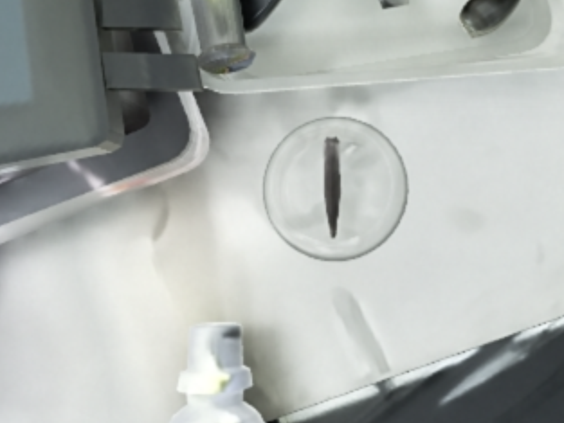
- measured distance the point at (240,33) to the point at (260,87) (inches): 0.6
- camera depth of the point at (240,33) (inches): 7.8
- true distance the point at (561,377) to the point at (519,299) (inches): 0.9
